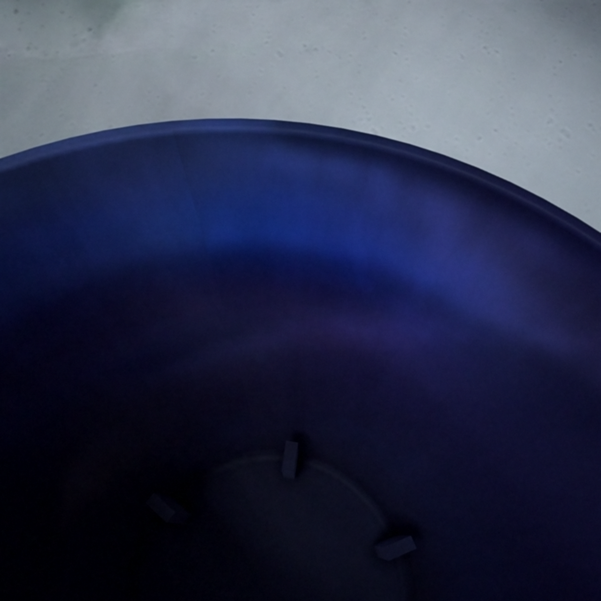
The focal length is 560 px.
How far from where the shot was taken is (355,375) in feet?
0.243

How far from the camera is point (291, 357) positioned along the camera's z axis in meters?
0.075

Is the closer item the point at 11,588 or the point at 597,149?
the point at 11,588

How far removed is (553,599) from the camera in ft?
0.198

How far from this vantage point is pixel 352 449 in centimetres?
9.5

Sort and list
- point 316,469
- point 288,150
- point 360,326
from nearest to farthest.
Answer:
1. point 288,150
2. point 360,326
3. point 316,469

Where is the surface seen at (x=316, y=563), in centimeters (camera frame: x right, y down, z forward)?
(0.3, 4.6, 9.9)

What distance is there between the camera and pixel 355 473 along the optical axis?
0.334ft

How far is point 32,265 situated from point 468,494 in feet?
0.193

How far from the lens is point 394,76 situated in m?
0.205

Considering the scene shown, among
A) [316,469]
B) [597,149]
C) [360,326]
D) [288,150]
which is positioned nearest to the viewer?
[288,150]

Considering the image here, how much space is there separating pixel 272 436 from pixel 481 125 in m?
0.148

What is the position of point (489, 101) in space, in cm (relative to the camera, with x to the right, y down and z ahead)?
(6.8, -7.2, 20.2)

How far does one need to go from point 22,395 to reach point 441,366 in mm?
45

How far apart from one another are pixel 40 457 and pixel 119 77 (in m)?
0.172

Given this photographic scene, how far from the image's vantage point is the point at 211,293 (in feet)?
0.201

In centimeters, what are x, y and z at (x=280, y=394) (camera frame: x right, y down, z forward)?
(-0.3, 1.4, 8.5)

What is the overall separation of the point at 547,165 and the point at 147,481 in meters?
0.169

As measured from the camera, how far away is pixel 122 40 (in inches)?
8.22

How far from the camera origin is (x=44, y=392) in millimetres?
62

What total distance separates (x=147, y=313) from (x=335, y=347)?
23 millimetres

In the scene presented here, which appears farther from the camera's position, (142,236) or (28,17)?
(28,17)

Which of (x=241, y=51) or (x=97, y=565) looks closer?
(x=97, y=565)
